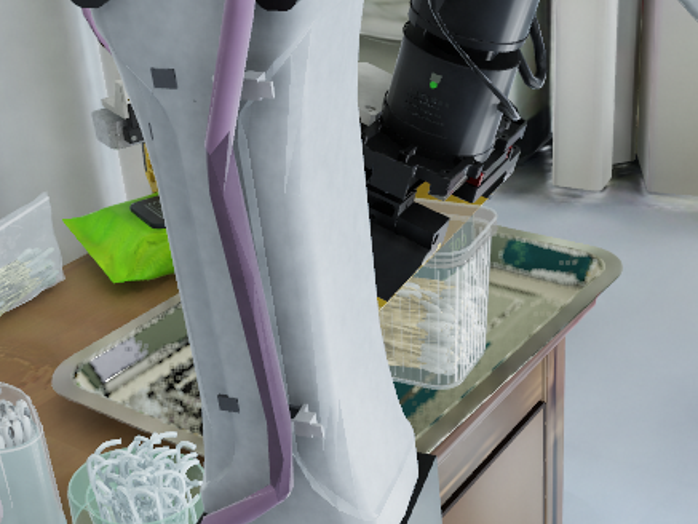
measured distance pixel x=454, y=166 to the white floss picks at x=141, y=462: 20.7 centimetres
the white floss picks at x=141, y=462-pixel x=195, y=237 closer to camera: Pixel x=195, y=237
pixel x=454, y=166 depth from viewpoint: 53.9 centimetres
